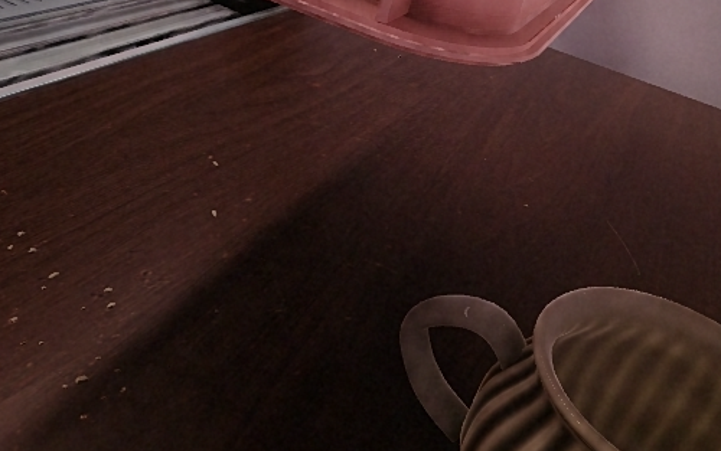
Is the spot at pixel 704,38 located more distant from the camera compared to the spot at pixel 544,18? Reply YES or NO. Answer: YES
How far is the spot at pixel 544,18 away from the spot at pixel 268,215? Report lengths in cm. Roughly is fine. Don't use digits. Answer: twenty-seven centimetres
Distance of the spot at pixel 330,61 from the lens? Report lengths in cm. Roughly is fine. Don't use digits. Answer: fifty-seven centimetres
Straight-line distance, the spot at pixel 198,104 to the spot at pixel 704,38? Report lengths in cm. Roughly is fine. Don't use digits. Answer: fifty-eight centimetres
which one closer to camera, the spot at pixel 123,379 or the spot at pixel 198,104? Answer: the spot at pixel 123,379
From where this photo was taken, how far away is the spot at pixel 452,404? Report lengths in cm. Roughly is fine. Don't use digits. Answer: twenty-five centimetres
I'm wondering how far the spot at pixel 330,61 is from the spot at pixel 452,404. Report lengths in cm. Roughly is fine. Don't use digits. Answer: thirty-eight centimetres
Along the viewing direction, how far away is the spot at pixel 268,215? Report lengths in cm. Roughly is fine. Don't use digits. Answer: thirty-six centimetres
